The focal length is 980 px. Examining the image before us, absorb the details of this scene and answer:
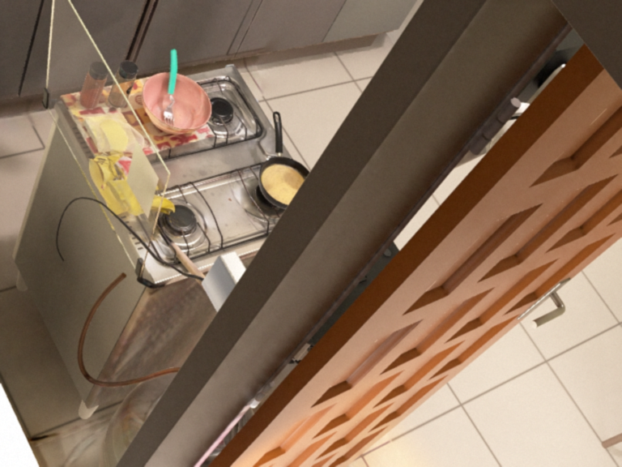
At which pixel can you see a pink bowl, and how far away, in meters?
(195,100), 2.246 meters

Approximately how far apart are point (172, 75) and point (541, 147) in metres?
1.325

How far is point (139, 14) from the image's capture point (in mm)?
2907

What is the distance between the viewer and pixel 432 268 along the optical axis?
4.111ft

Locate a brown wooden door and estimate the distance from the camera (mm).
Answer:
[509, 223], 1316 mm

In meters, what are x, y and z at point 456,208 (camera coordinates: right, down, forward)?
(0.166, -0.028, 1.122)

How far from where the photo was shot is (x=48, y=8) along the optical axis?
8.792ft

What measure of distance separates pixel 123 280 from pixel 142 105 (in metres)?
0.399

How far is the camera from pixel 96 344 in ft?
7.758

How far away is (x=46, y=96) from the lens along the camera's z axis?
209.5 centimetres

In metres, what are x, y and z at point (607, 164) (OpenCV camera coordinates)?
(0.386, -0.089, 1.284)

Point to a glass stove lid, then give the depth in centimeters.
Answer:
[119,178], 189.5 centimeters

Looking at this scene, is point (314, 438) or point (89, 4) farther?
point (89, 4)

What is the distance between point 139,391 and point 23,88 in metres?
1.077

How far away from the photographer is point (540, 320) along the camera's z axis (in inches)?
77.13

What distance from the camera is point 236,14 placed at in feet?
10.401

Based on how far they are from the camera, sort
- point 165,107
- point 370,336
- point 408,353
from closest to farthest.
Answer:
point 370,336
point 408,353
point 165,107

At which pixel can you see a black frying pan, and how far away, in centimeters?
(296, 165), 229.0 centimeters

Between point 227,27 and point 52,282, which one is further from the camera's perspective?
point 227,27

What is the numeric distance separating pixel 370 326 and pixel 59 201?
1199mm

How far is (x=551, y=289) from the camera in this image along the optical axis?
6.566ft
